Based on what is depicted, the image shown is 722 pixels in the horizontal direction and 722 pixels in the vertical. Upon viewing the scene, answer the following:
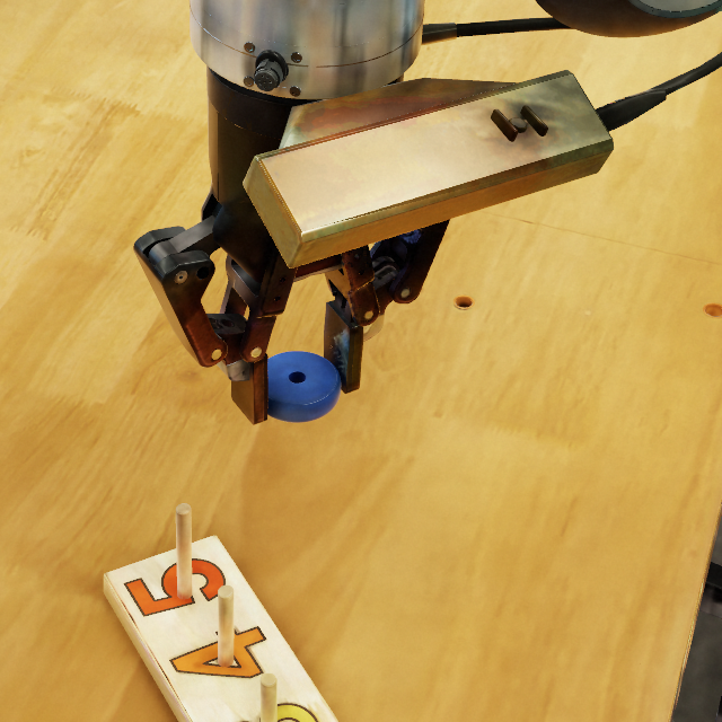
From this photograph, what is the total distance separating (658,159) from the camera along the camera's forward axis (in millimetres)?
1137

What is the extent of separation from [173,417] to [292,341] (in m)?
0.082

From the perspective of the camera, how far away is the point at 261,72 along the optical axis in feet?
2.313

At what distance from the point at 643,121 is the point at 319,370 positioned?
37.9 cm

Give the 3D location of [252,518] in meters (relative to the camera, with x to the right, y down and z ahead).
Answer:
(-0.050, 0.072, 0.907)

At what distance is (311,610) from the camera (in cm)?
86.7

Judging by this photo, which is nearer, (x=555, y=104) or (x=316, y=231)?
(x=316, y=231)

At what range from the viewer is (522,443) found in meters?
0.953

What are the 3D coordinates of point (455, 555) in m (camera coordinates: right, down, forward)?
(0.043, 0.088, 0.896)

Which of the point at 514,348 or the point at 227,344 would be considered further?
the point at 514,348

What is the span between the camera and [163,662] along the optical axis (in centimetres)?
82.6

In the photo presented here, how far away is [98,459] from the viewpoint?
931 millimetres

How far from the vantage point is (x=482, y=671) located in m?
0.845

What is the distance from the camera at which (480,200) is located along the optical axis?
71.2 centimetres

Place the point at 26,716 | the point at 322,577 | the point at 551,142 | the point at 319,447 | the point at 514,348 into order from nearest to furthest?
the point at 551,142 → the point at 26,716 → the point at 322,577 → the point at 319,447 → the point at 514,348

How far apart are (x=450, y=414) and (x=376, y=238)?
0.279 meters

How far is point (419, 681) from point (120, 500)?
0.169 m
